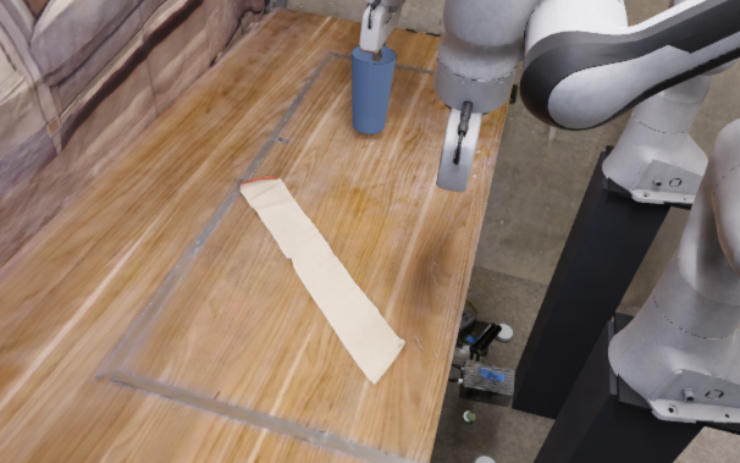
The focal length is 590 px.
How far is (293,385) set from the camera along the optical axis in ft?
2.738

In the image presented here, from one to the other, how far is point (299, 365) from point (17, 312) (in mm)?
441

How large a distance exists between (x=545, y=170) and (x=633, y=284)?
560 millimetres

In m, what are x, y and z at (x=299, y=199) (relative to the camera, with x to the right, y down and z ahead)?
(-0.134, -0.061, 1.129)

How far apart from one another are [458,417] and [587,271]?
2.179ft

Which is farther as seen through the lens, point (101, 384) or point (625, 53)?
point (101, 384)

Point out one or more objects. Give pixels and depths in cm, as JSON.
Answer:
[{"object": "blue cup", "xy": [365, 75], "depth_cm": 116.5}, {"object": "beige cloth strip", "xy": [354, 332], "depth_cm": 90.4}]

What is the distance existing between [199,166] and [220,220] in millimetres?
172

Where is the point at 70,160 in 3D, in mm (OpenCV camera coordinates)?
(-529, -125, 1046)

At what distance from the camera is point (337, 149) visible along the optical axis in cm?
125.5

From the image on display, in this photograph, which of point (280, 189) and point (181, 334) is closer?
point (181, 334)

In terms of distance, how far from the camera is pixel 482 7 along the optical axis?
0.549m

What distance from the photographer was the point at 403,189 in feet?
3.831

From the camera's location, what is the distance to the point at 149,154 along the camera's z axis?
120.7 cm

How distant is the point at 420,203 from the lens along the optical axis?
1140 mm

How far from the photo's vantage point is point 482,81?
0.614 meters

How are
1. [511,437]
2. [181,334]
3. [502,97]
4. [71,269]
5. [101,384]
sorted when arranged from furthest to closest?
[511,437] > [71,269] > [181,334] > [101,384] > [502,97]

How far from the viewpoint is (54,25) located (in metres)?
0.909
